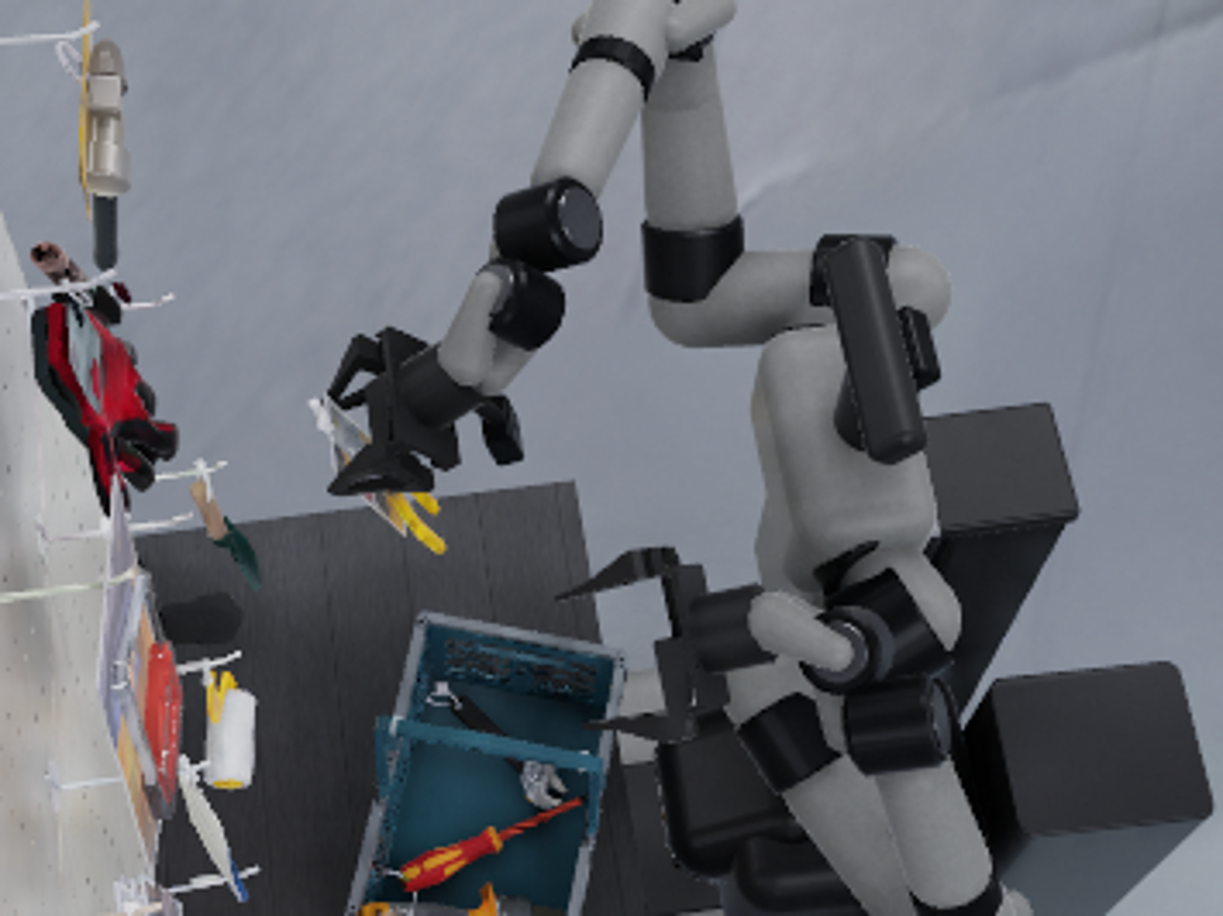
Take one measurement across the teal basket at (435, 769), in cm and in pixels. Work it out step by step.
Actual size ~ 20.1 cm
Edges: (376, 784), (598, 826)
Size in pixels = sqrt((598 - 376)**2 + (826 - 784)**2) = 226 px
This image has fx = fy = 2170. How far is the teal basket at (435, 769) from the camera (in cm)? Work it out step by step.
Depth = focal length * actual size / size in pixels = 2170 * 20.1 / 226 = 193.0 cm
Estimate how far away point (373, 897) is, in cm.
197.5
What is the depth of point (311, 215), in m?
3.38
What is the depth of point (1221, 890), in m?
2.92
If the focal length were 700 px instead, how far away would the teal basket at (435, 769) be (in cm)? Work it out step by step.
Depth = focal length * actual size / size in pixels = 700 * 20.1 / 226 = 62.3 cm
